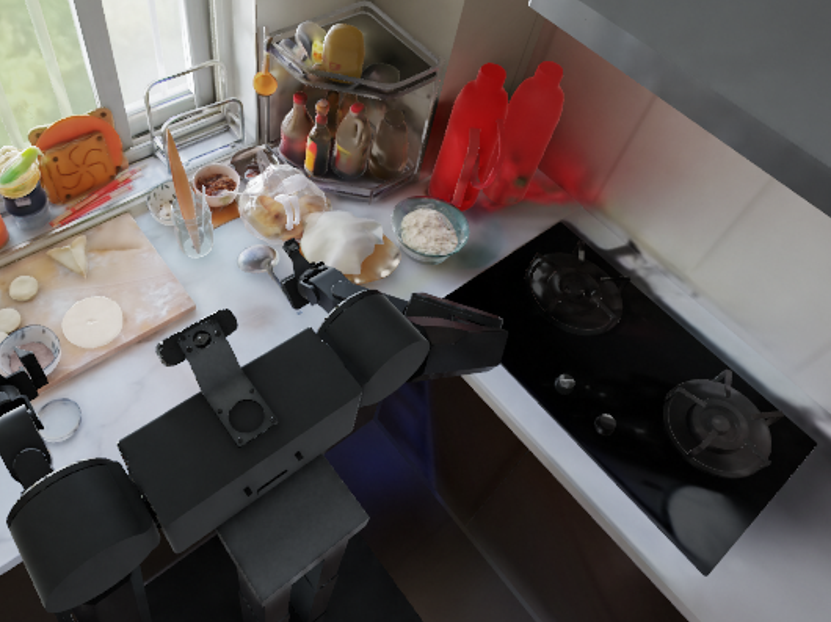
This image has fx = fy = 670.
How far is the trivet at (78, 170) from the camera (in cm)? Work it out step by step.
Physical size ≈ 13.0 cm
Endpoints: (53, 180), (108, 159)
Apparent size = √((108 - 53)² + (180 - 159)²) = 59 px
Distance from the camera = focal length · physical size / apparent size = 670 · 13.0 / 59 = 147.6 cm
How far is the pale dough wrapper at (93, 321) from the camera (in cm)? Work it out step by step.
Physical size ≈ 12.0 cm
Endpoints: (62, 321), (121, 321)
Apparent size = 121 - 62 = 59 px
Distance from the camera = focal length · physical size / apparent size = 670 · 12.0 / 59 = 136.3 cm
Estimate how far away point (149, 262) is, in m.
1.527
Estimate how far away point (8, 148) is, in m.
1.426
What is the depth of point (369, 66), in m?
1.460
